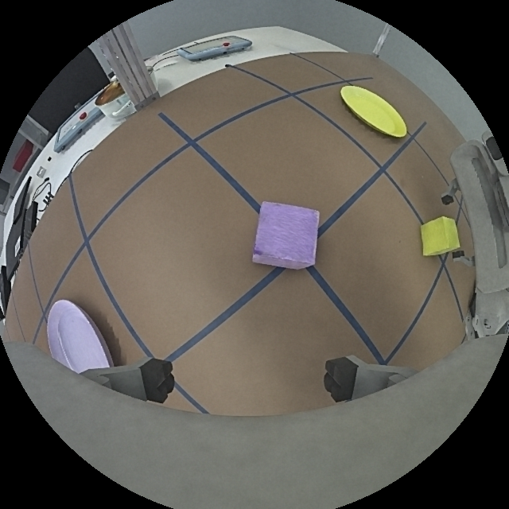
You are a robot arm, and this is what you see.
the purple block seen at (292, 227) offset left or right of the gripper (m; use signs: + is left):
-0.042
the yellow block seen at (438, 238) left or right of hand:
right
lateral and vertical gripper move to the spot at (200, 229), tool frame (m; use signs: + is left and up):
0.065, 0.117
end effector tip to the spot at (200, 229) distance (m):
0.197
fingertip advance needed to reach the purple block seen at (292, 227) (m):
0.082
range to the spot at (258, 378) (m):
0.207
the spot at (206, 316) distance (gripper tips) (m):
0.154
